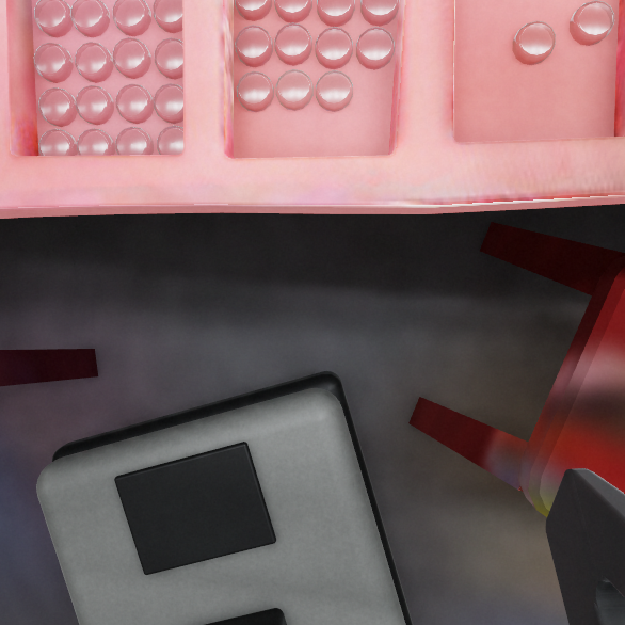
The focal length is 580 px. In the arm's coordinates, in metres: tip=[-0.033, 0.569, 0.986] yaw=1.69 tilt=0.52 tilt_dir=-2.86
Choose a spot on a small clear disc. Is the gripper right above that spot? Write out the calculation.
Small clear disc: pixel (535, 44)
Going straight down, the gripper lands at: (329, 295)
Error right in the picture ~ 0.081 m
Error up in the picture ~ 0.116 m
Picture right, in the arm's axes = (cos(yaw), sin(yaw)) = (cos(1.69), sin(1.69)) = (-0.119, 0.993)
Picture up, in the arm's axes = (-sin(yaw), cos(yaw)) = (-0.993, -0.119)
Move = error right * picture right + error up * picture up = 0.081 * (-0.119, 0.993) + 0.116 * (-0.993, -0.119) = (-0.125, 0.067) m
Target = tip + move = (-0.033, 0.569) + (-0.125, 0.067) = (-0.158, 0.636) m
Distance to move = sqrt((-0.125)**2 + 0.067**2) = 0.142 m
Lined up (within 0.02 m)? 0.142 >= 0.02, so no
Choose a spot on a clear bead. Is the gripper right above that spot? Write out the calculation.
Clear bead: pixel (250, 95)
Going straight down, the gripper lands at: (329, 295)
Error right in the picture ~ -0.022 m
Error up in the picture ~ 0.100 m
Picture right, in the arm's axes = (cos(yaw), sin(yaw)) = (cos(1.69), sin(1.69)) = (-0.119, 0.993)
Picture up, in the arm's axes = (-sin(yaw), cos(yaw)) = (-0.993, -0.119)
Move = error right * picture right + error up * picture up = -0.022 * (-0.119, 0.993) + 0.100 * (-0.993, -0.119) = (-0.097, -0.034) m
Target = tip + move = (-0.033, 0.569) + (-0.097, -0.034) = (-0.130, 0.535) m
Distance to move = sqrt((-0.097)**2 + (-0.034)**2) = 0.103 m
Lined up (within 0.02 m)? 0.103 >= 0.02, so no
